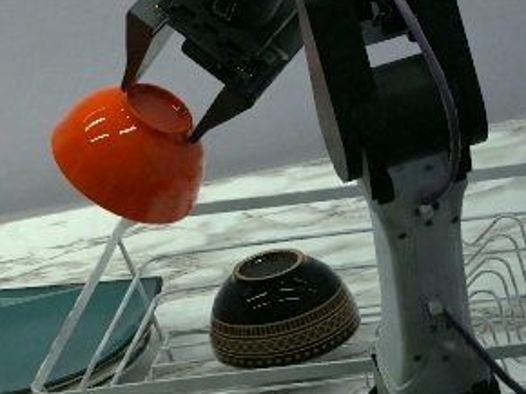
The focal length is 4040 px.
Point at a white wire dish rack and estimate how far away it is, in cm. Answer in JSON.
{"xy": [361, 365], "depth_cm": 273.0}
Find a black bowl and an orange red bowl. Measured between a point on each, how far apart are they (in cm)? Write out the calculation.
Black bowl: at (307, 322), depth ≈ 294.4 cm
Orange red bowl: at (149, 122), depth ≈ 279.2 cm
Gap across the image ≈ 18.1 cm
Depth gap = 294.4 - 279.2 = 15.2 cm
Straight-line distance = sqrt(gap across the image^2 + depth gap^2) = sqrt(18.1^2 + 15.2^2) = 23.6 cm
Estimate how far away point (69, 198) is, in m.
3.437
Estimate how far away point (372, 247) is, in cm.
318.9
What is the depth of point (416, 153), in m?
2.432
